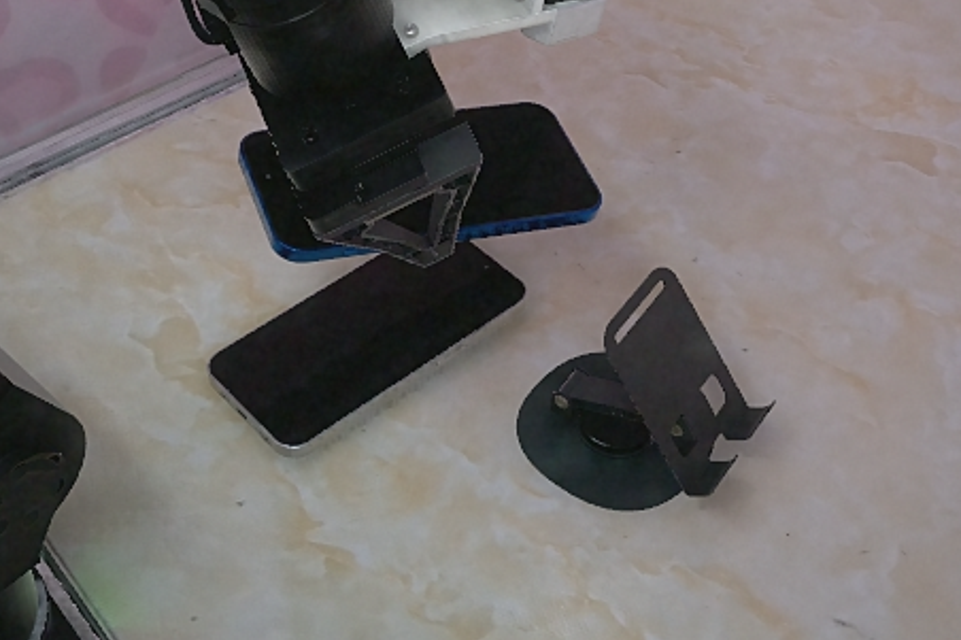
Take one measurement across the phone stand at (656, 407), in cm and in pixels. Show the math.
Real size ≈ 8.8 cm
Endpoints: (569, 493), (716, 349)
Apparent size = sqrt((716 - 569)^2 + (493 - 349)^2) = 206 px
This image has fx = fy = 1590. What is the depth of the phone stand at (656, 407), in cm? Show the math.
Depth = focal length * real size / apparent size = 1590 * 8.8 / 206 = 67.9 cm
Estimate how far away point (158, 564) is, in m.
0.66
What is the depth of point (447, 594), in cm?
64.9
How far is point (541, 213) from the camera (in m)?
0.67
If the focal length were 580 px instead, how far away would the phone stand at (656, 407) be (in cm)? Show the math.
Depth = focal length * real size / apparent size = 580 * 8.8 / 206 = 24.8 cm
